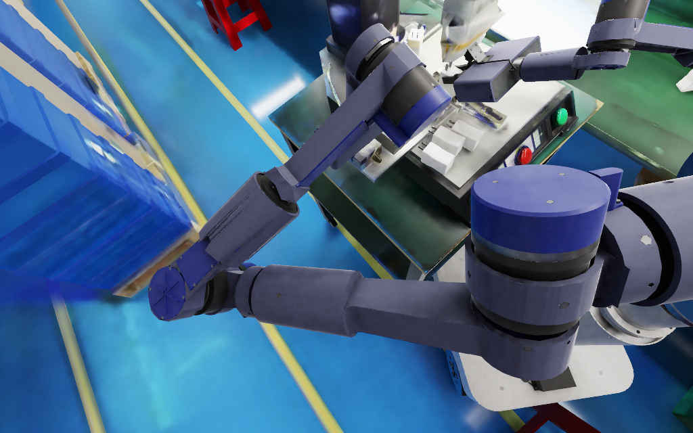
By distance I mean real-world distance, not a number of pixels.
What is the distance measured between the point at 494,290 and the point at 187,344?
1711 millimetres

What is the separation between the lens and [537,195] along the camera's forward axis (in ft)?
0.662

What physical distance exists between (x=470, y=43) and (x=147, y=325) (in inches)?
74.35

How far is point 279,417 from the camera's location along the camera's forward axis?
1.359 meters

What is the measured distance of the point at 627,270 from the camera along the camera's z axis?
0.203 m

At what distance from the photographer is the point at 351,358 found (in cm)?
141.5

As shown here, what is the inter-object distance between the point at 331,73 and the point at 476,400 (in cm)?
115.5

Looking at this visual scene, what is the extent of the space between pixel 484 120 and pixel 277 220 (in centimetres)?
60.1

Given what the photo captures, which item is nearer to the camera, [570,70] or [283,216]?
[283,216]

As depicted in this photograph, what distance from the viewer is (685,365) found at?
1.249 metres

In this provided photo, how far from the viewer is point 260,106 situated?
6.911ft

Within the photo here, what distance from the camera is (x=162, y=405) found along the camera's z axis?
4.721 ft

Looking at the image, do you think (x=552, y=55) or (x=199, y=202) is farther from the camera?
(x=199, y=202)

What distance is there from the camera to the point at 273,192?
309mm

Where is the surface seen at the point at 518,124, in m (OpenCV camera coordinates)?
(0.399, -0.214, 0.697)

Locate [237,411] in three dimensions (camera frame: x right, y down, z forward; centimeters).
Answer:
(-50.5, 90.0, 139.0)

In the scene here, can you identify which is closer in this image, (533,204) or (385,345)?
(533,204)
